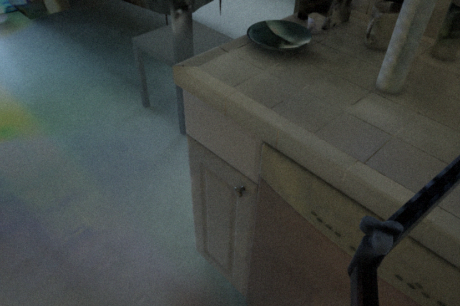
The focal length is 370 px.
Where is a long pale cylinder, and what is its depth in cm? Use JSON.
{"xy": [389, 81], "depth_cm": 81.9}
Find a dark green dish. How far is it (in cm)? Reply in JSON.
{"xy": [277, 39], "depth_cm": 101.7}
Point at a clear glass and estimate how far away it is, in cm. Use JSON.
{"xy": [451, 25], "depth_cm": 90.7}
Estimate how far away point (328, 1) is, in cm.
102.6
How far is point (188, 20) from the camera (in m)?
1.72
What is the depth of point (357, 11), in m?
1.15
